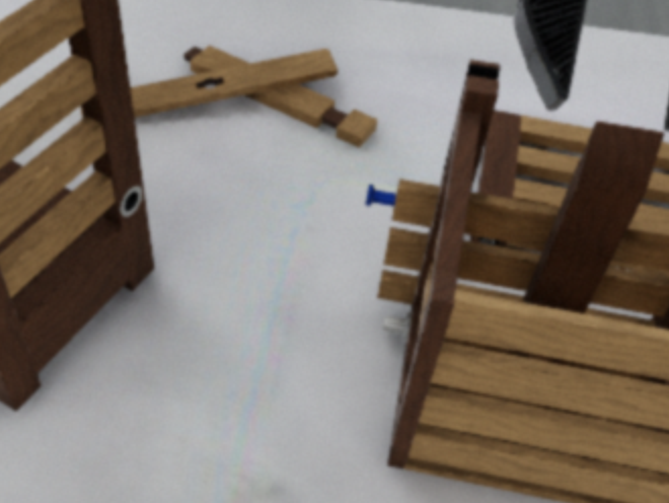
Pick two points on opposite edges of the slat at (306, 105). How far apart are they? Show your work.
True span ≈ 7.4 cm
Edges: (268, 89), (370, 134)
Span in pixels = √((370 - 268)² + (134 - 89)²) = 111 px
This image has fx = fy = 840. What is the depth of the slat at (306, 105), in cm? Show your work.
Distance from the camera = focal length · true span / span in pixels = 840 · 7.4 / 111 = 56.0 cm
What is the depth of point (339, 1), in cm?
63.4
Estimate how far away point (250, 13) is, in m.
0.617
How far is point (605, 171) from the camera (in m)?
0.330
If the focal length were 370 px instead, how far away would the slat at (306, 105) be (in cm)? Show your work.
Distance from the camera = focal length · true span / span in pixels = 370 · 7.4 / 111 = 24.7 cm
